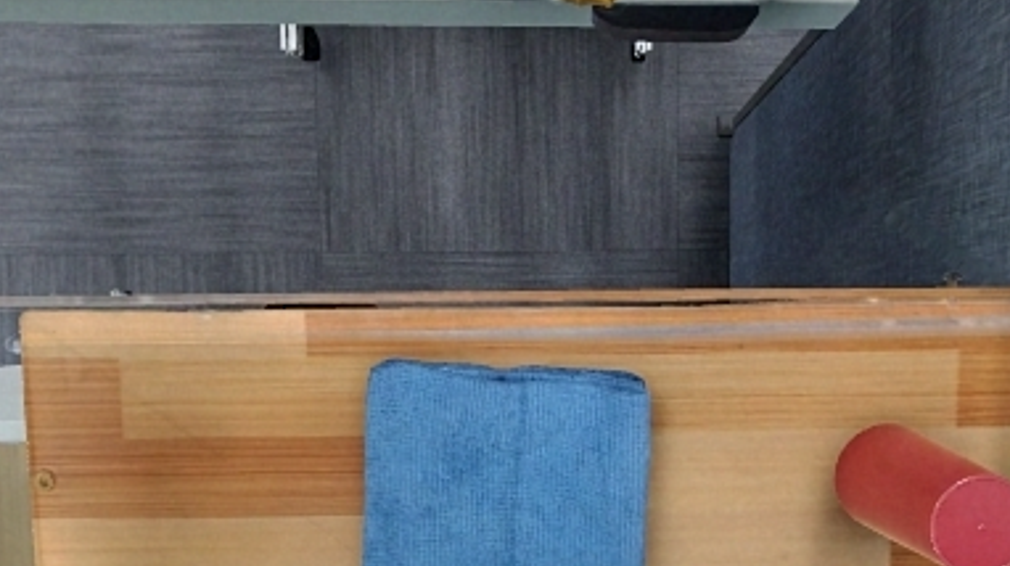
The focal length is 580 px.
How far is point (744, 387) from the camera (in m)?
0.224
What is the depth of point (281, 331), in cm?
21.8
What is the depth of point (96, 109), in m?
0.786
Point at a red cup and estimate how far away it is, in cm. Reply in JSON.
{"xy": [939, 493], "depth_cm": 17.5}
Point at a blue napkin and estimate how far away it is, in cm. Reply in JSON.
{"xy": [501, 509], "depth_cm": 21.6}
